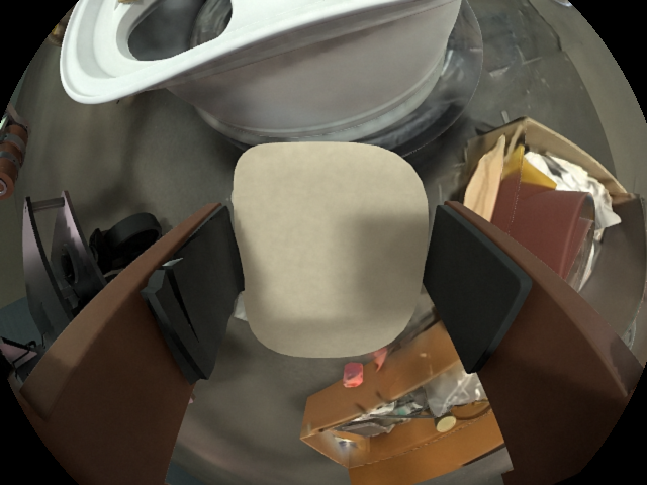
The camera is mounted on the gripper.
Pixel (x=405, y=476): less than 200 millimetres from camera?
no
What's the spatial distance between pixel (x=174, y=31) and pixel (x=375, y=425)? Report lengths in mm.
952 millimetres
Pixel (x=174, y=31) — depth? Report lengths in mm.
234 millimetres
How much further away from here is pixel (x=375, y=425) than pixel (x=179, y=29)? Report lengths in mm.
229 millimetres
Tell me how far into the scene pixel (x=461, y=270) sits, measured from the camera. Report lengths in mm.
46 millimetres
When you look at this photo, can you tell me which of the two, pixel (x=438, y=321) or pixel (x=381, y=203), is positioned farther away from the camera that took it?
pixel (x=438, y=321)
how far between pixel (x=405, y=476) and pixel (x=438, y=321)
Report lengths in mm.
460 millimetres
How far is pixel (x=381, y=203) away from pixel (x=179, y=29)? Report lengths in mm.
492 millimetres
